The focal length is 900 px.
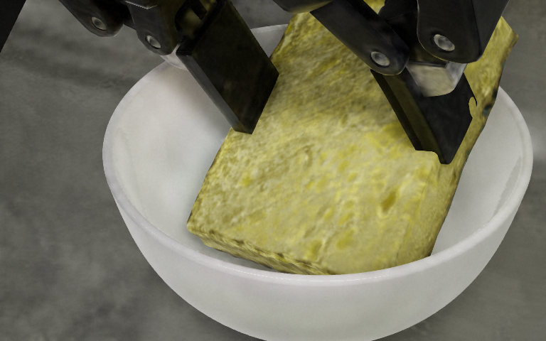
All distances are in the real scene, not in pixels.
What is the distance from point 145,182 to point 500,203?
10.3 centimetres

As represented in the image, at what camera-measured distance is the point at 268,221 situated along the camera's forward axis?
0.812 ft

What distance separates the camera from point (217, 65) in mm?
255

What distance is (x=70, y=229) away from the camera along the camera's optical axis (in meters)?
0.295

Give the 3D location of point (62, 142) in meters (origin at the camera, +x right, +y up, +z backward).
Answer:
(-0.077, 0.010, -0.330)

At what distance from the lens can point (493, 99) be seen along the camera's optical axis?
0.785 feet

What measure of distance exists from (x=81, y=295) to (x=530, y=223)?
145 millimetres

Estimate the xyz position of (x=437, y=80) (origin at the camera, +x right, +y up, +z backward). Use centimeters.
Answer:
(3.7, 2.0, -20.4)

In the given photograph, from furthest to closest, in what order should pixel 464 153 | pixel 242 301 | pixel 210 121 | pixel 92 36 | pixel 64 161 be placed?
pixel 92 36, pixel 64 161, pixel 210 121, pixel 464 153, pixel 242 301

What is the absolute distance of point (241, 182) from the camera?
0.262m

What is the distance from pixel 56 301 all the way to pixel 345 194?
0.096 metres

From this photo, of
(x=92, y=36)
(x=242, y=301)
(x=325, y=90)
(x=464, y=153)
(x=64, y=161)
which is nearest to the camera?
(x=242, y=301)

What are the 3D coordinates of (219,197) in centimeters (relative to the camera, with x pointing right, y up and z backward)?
(-1.6, -0.8, -26.4)

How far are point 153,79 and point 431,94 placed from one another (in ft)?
0.319

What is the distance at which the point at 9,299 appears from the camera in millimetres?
271

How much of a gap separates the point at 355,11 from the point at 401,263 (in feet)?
0.220

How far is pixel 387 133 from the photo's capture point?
23.8cm

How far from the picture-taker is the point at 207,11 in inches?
9.89

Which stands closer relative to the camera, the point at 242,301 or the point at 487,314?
the point at 242,301

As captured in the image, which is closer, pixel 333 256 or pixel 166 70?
pixel 333 256

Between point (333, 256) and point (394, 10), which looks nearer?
point (394, 10)

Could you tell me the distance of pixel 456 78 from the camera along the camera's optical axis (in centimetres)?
20.1
